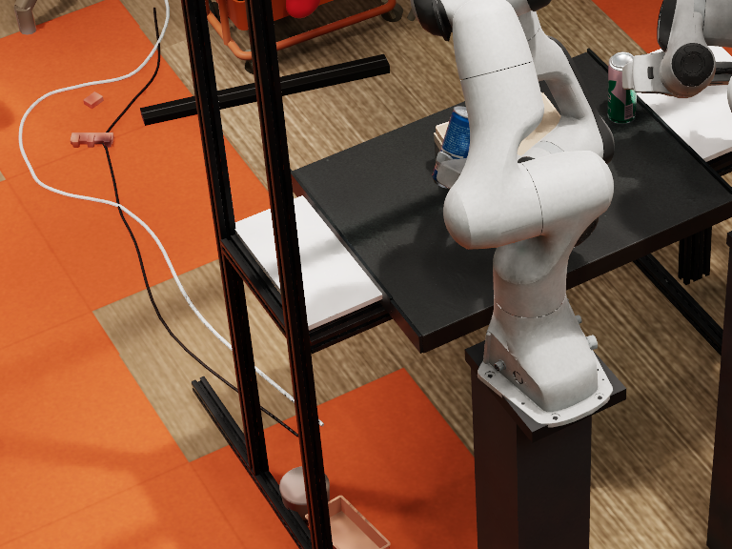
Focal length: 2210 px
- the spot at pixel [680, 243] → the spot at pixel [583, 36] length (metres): 0.89
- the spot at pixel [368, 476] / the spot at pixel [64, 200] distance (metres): 1.10
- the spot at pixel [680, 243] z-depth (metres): 4.64
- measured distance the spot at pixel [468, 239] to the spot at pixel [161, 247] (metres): 1.82
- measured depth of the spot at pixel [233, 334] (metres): 4.14
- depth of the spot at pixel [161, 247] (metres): 4.91
